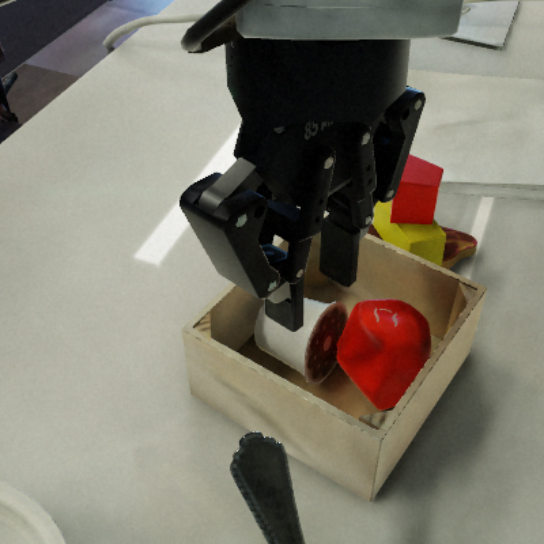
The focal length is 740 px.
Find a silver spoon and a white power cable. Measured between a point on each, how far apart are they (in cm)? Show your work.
Silver spoon: at (265, 502), depth ≈ 32.1 cm
White power cable: at (178, 19), depth ≈ 72.3 cm
Difference across the image ≈ 37.2 cm
Depth difference = 72.3 - 32.1 = 40.2 cm
Straight-line distance = √(difference across the image² + depth difference²) = √(37.2² + 40.2²) = 54.8 cm
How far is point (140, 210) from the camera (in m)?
0.577
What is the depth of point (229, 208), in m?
0.279
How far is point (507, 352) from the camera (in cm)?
50.1
